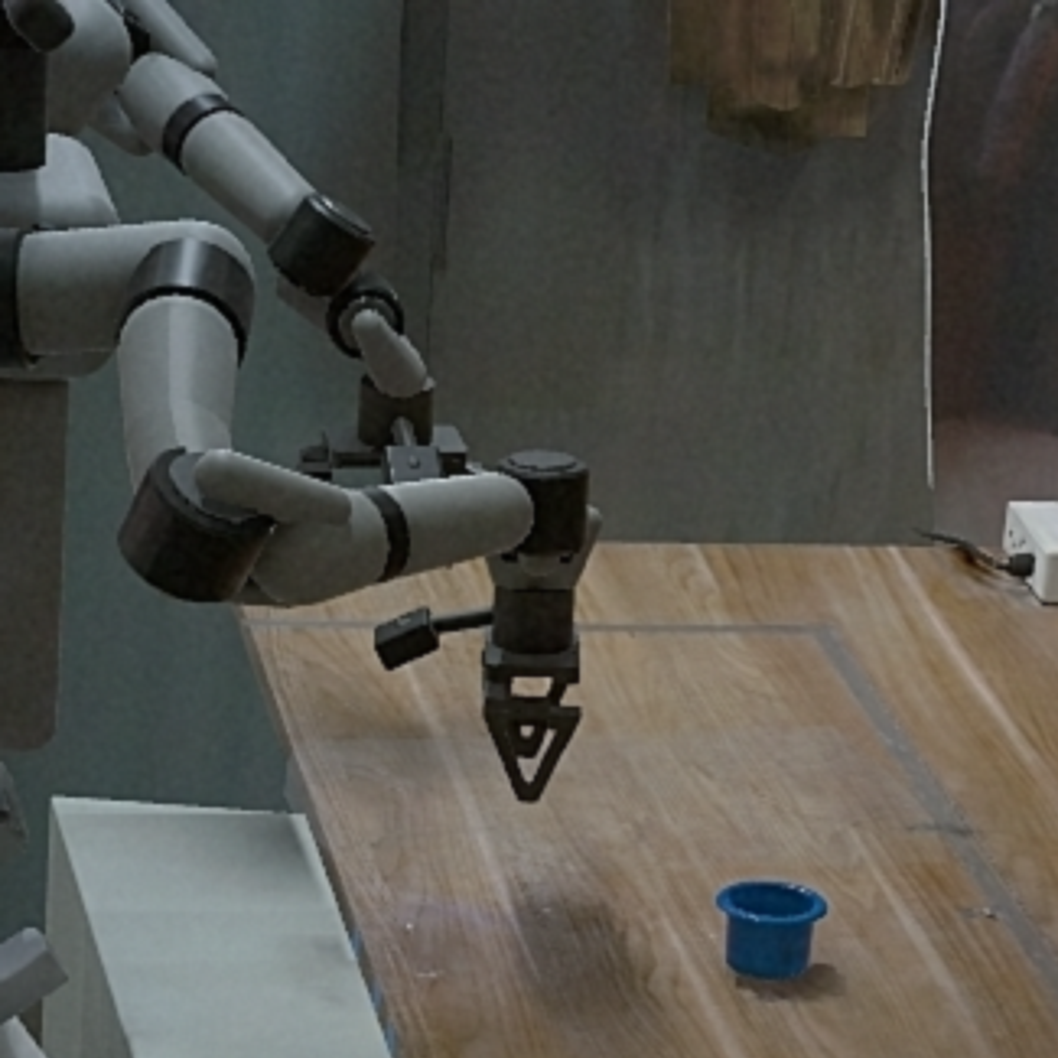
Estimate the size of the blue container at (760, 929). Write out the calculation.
True span ≈ 5.9 cm
Edge pixels: (726, 929), (813, 929)
Span in the image = 813 − 726 = 87 px
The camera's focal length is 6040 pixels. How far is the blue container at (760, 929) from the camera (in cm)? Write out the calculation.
Distance from the camera = focal length × true span / span in the image = 6040 × 5.9 / 87 = 409.6 cm
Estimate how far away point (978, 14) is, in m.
5.141
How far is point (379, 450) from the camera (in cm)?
450.5
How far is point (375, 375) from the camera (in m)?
4.485
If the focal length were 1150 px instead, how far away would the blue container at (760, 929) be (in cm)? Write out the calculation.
Distance from the camera = focal length × true span / span in the image = 1150 × 5.9 / 87 = 78.0 cm
